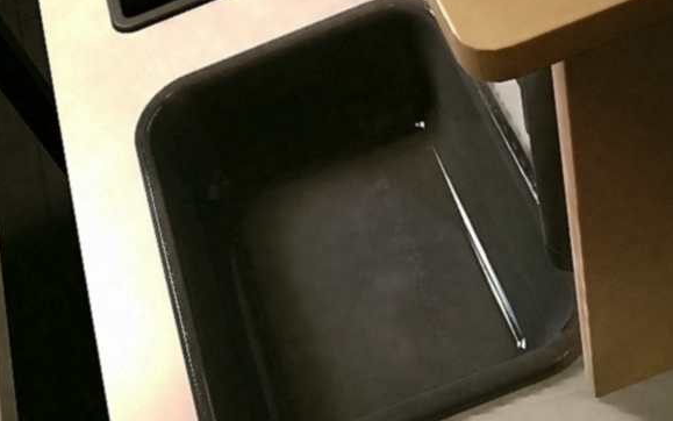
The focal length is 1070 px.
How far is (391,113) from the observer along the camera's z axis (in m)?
0.610

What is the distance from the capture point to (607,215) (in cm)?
32.3

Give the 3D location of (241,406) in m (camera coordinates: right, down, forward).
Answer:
(-0.045, 0.092, 0.500)

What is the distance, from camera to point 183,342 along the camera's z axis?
1.582 ft

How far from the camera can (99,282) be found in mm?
520

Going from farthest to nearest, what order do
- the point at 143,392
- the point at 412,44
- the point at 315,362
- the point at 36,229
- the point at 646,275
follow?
the point at 36,229 → the point at 412,44 → the point at 315,362 → the point at 143,392 → the point at 646,275

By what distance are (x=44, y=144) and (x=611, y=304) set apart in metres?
0.931

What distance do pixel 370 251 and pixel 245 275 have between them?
0.069m

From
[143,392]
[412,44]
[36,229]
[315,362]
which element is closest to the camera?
[143,392]

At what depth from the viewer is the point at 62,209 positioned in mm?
1308

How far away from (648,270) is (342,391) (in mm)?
206

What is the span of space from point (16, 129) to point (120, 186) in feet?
3.004

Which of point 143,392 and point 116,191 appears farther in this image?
point 116,191

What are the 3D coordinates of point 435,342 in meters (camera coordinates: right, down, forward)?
(0.049, 0.065, 0.525)

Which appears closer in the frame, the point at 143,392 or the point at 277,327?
the point at 143,392

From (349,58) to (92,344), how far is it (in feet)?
2.292

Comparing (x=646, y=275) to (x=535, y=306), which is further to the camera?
(x=535, y=306)

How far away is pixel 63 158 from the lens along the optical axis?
3.987ft

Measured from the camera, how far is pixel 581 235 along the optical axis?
32.8 cm

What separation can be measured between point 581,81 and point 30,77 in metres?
0.931

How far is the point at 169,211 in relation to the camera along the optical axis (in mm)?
532

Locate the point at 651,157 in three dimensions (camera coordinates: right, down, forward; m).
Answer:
(0.090, -0.015, 0.306)

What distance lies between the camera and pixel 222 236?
0.589 meters
